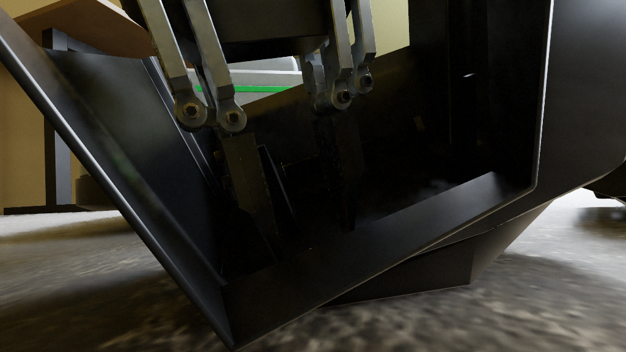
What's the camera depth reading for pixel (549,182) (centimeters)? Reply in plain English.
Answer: Pixel (549,182) lies at roughly 11.6 cm from the camera.
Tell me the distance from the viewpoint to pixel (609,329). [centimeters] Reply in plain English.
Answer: The depth of pixel (609,329) is 9.2 cm.
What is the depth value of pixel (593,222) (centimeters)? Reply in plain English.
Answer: Pixel (593,222) has a depth from the camera of 27.8 cm.
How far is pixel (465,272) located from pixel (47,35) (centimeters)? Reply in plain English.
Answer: A string stretched from pixel (465,272) to pixel (47,35) would measure 178.1 cm.
